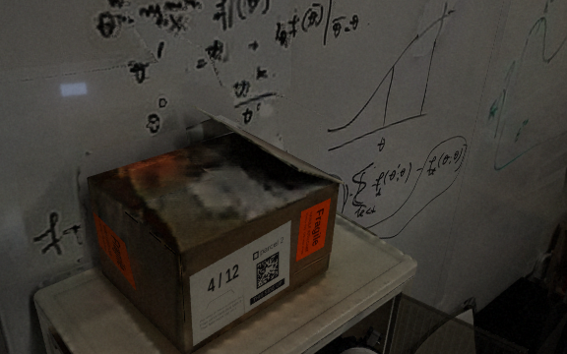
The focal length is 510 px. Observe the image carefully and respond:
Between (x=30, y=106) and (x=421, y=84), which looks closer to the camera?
(x=30, y=106)

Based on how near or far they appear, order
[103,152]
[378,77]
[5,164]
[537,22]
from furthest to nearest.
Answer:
[537,22] > [378,77] > [103,152] > [5,164]

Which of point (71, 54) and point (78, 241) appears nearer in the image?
point (71, 54)

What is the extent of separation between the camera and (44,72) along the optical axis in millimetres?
612

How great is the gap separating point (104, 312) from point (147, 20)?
1.260 ft

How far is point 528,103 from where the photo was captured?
5.257ft

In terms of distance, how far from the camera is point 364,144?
110.0 centimetres

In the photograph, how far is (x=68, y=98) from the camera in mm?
643

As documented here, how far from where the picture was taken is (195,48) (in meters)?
0.73

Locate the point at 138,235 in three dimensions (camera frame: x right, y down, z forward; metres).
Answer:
(-0.167, 0.067, 0.593)

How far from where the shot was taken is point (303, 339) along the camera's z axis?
635 mm

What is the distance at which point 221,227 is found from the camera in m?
0.57

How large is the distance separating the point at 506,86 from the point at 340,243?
2.991 feet

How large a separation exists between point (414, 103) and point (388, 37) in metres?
0.21

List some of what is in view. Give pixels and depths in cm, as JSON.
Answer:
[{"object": "cardboard box", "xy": [156, 245], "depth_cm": 56.5}]

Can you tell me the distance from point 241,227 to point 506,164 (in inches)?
53.02

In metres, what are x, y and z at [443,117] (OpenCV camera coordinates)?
(0.403, -0.150, 1.281)

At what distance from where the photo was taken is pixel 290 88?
0.89m
